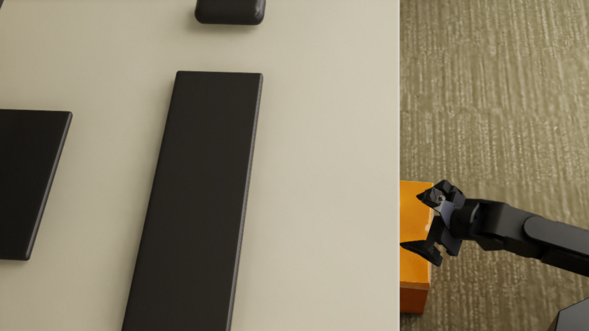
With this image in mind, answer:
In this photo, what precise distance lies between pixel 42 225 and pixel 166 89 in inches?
10.62

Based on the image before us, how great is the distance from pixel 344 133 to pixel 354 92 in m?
0.08

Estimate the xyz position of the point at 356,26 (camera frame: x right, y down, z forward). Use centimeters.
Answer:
(9.6, -21.7, 119.6)

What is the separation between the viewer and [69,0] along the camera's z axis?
1.26 meters

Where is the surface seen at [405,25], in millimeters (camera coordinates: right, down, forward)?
(322, -406, 2228)

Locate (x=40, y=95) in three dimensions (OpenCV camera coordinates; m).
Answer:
(-0.378, -0.105, 1.144)

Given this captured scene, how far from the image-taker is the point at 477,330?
1.70m

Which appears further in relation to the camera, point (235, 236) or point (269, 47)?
point (269, 47)

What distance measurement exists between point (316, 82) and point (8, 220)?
469 millimetres

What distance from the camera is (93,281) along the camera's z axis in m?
0.97

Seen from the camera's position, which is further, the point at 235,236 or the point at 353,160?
the point at 353,160

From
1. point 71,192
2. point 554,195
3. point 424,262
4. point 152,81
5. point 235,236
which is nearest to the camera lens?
point 235,236

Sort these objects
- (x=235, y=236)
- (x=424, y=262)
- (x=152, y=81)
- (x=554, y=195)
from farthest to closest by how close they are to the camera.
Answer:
(x=554, y=195), (x=424, y=262), (x=152, y=81), (x=235, y=236)

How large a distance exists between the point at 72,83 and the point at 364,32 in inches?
17.73

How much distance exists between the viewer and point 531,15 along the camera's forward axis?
222.9cm

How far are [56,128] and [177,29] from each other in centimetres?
25.1

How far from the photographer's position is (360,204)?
3.322ft

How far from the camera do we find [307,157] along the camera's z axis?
1059mm

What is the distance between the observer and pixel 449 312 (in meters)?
1.73

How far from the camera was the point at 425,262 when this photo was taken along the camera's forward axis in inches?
63.57

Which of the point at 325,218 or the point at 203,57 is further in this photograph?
the point at 203,57

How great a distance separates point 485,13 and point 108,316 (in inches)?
64.76

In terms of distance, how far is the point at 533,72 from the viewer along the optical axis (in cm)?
210.9
